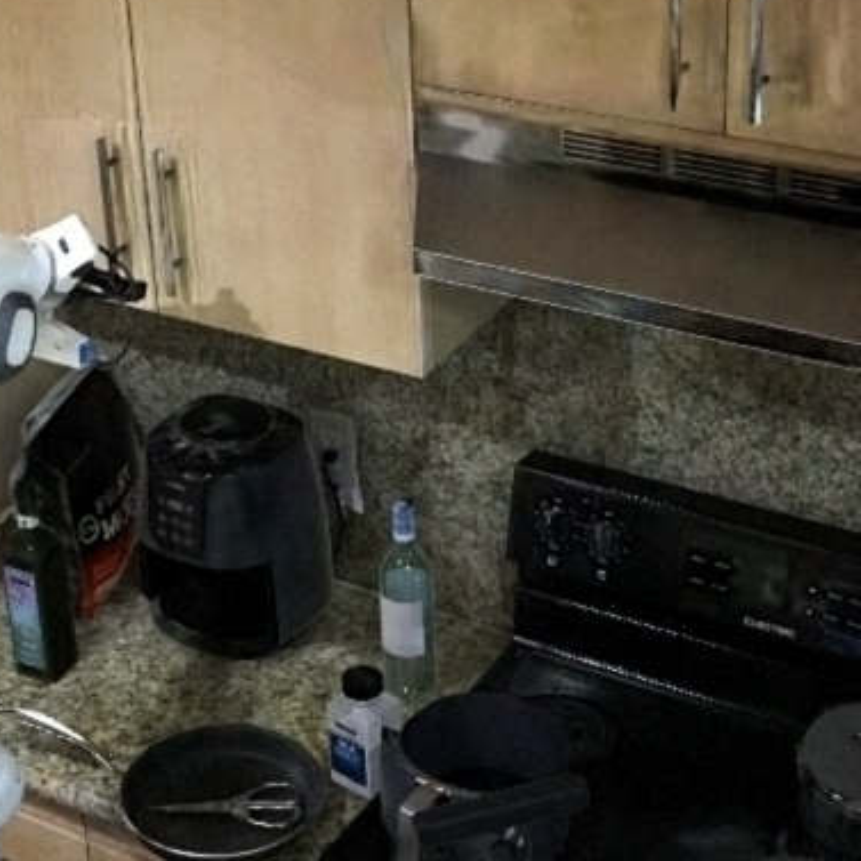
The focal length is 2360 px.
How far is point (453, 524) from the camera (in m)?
3.414
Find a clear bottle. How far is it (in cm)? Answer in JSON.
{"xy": [414, 645], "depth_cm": 327.2}
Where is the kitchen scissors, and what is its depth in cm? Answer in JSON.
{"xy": [252, 805], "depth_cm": 312.3}
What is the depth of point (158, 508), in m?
3.370
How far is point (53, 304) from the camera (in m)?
2.865
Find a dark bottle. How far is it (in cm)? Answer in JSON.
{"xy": [35, 592], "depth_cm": 335.6}
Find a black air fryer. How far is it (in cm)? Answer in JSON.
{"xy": [218, 537], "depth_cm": 333.2}
